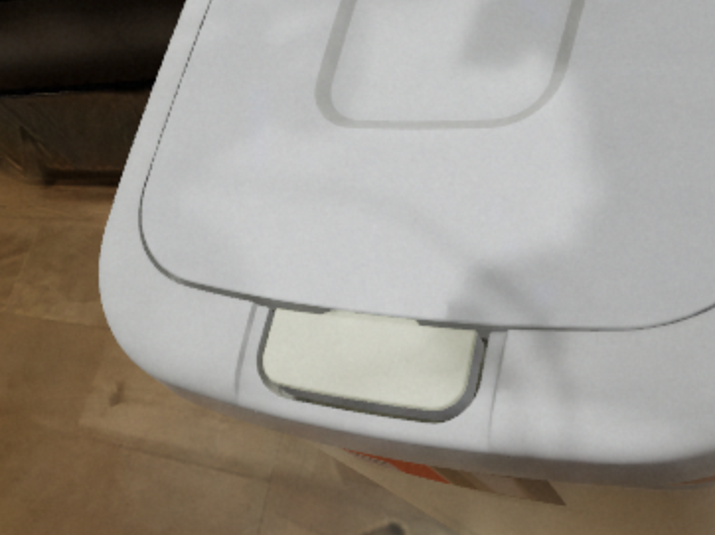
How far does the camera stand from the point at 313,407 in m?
0.322

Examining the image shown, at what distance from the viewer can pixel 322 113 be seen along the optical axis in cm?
36.8

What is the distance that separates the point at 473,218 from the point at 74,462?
2.860ft

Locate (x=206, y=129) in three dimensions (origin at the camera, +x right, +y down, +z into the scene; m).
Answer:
(-0.071, -0.064, 0.393)

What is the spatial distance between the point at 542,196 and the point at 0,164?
1258 mm

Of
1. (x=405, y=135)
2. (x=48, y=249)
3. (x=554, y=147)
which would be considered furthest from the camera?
(x=48, y=249)

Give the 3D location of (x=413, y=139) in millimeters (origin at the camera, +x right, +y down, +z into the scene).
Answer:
(22, -51, 345)

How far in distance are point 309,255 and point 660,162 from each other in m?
0.131

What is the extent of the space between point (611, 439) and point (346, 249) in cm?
12.0

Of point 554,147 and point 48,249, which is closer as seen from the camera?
point 554,147

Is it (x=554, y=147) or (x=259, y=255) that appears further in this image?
(x=259, y=255)

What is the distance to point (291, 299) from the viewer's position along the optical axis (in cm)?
33.7

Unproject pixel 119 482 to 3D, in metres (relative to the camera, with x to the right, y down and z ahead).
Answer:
(-0.294, 0.267, 1.007)

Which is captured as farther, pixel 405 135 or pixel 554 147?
pixel 405 135

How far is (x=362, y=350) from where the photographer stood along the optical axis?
315 mm

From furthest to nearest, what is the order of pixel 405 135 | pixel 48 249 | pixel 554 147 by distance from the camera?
pixel 48 249 → pixel 405 135 → pixel 554 147

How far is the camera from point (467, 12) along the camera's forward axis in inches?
14.43

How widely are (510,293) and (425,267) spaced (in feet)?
0.110

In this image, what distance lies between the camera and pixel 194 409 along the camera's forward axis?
40.11 inches

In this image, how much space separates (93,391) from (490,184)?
881 millimetres

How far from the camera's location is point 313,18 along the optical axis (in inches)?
15.56

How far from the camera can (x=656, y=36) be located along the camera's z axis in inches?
12.91

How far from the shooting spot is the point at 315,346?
0.323 metres
